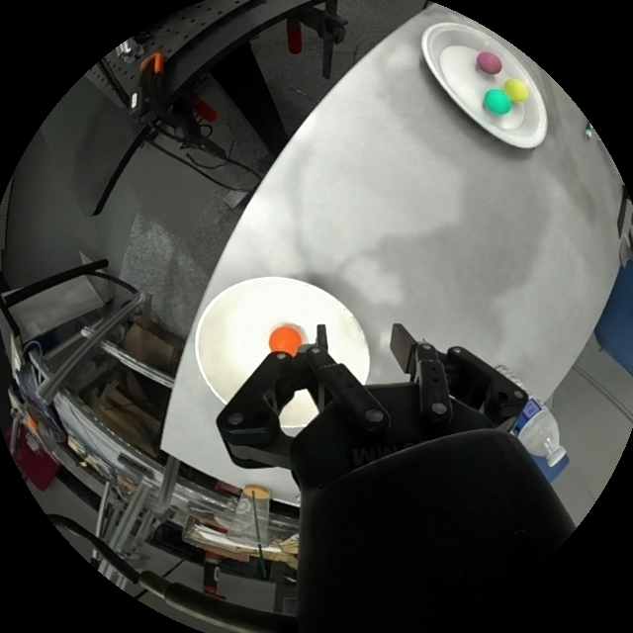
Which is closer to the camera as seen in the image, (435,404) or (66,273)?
(435,404)

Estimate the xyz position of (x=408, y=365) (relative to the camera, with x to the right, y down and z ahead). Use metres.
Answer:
(0.059, 0.031, 0.137)

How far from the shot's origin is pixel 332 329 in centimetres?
26.4

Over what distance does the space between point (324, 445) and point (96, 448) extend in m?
1.159

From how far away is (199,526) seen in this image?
474 mm

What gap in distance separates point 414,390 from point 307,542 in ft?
0.250

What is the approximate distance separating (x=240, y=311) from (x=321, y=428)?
0.203 metres

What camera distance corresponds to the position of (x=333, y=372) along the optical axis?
97 mm

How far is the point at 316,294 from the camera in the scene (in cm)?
23.4

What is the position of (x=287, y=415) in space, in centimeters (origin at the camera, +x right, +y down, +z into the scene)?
(-3.5, 12.1, 26.2)

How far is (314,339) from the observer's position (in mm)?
281

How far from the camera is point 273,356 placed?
11.7 centimetres

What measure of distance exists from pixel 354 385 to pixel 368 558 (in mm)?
67

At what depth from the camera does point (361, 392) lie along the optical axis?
0.084m

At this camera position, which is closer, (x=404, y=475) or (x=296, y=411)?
(x=404, y=475)

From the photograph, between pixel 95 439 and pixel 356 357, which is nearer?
pixel 356 357

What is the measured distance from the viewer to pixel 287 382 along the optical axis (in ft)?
0.386

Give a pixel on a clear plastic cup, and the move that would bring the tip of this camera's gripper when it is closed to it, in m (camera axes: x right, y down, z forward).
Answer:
(243, 519), offset (-0.189, 0.426, 0.173)
